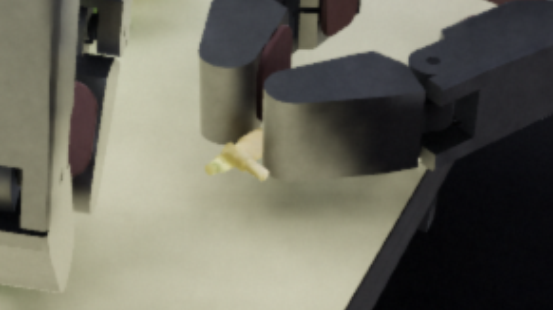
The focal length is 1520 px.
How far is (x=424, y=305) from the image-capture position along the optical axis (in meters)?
1.889

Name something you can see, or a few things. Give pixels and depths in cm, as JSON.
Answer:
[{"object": "yellow connector", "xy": [232, 158], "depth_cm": 53.0}]

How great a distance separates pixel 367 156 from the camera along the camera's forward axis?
0.527m

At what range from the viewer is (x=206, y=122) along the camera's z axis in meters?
0.542

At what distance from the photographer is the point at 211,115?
53.8cm

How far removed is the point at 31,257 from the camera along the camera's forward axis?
42.5 cm

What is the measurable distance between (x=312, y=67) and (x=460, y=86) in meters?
0.051

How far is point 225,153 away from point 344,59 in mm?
53

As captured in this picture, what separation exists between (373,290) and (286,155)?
0.189ft

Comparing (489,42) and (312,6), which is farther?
(312,6)

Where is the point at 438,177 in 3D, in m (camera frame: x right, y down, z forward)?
(0.066, 0.009, 0.618)

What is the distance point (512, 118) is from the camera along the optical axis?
54.9 cm

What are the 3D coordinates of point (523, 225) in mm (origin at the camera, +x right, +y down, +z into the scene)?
(342, 97, 2103)

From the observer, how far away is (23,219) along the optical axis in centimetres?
40.2

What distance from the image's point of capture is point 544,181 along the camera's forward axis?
87.74 inches

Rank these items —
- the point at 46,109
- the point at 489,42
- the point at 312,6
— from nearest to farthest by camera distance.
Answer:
the point at 46,109 → the point at 489,42 → the point at 312,6

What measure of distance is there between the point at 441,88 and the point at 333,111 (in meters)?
0.038
